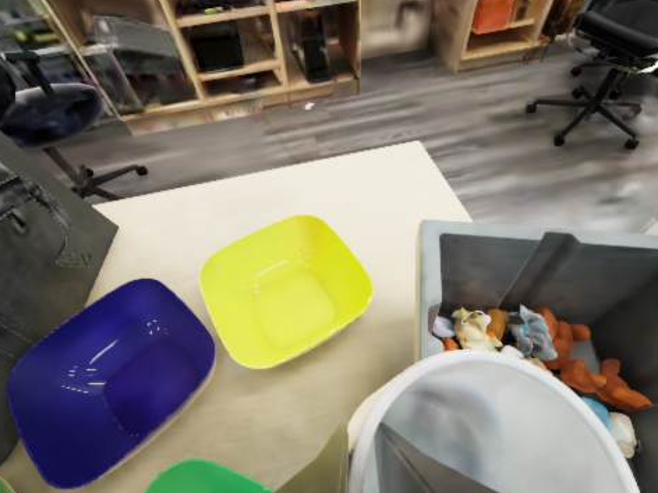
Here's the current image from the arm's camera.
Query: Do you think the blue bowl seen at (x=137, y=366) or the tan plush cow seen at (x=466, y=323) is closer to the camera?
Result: The tan plush cow is in front.
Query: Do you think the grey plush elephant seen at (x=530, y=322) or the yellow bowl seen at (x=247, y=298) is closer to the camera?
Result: The grey plush elephant is in front.
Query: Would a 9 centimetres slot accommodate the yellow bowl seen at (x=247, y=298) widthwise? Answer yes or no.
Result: no
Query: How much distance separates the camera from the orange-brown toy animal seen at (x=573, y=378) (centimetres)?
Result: Roughly 35.3 centimetres.
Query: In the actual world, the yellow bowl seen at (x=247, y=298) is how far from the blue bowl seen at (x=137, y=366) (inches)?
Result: Roughly 6.7 inches.
